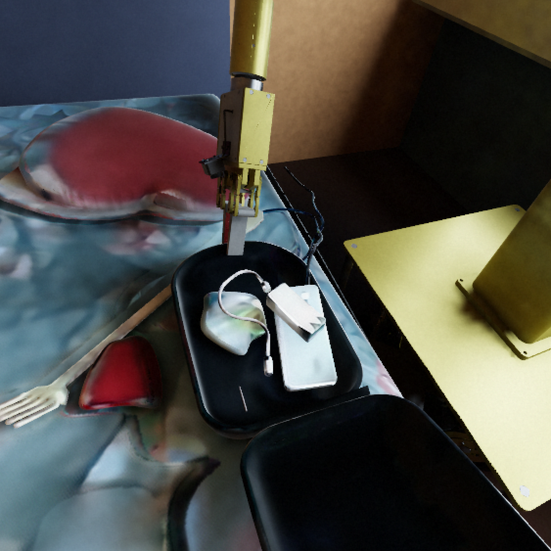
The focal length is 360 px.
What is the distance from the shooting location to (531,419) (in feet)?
1.745

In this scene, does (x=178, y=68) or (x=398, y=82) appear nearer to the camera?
(x=178, y=68)

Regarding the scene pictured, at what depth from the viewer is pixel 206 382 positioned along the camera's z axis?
415mm

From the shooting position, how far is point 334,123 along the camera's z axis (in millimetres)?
1396

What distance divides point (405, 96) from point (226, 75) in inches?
30.63

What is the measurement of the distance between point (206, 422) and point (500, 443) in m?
0.415

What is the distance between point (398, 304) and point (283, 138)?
3.075ft

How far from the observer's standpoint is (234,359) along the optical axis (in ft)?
1.449

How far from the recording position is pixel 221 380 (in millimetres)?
424

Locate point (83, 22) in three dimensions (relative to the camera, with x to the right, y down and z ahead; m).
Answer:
(-0.442, -0.585, 0.836)

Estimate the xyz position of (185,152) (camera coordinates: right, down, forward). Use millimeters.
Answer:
(-150, -207, 608)

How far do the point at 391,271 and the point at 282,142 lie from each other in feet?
2.839

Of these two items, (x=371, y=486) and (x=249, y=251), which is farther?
(x=249, y=251)

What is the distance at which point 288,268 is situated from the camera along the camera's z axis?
553 millimetres

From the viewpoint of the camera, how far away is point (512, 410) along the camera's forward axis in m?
0.539

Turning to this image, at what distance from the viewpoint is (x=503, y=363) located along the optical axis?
0.589 m

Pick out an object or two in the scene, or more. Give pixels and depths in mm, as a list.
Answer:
- red heart cushion (128, 175): 578 mm
- dark cable (310, 256): 520 mm
- cream back scratcher (39, 400): 411 mm
- white adapter (304, 312): 441 mm
- dark red rounded block (130, 362): 433 mm
- small translucent packet (238, 340): 437 mm

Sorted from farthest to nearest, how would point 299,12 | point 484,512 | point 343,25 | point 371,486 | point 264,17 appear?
1. point 343,25
2. point 299,12
3. point 264,17
4. point 371,486
5. point 484,512
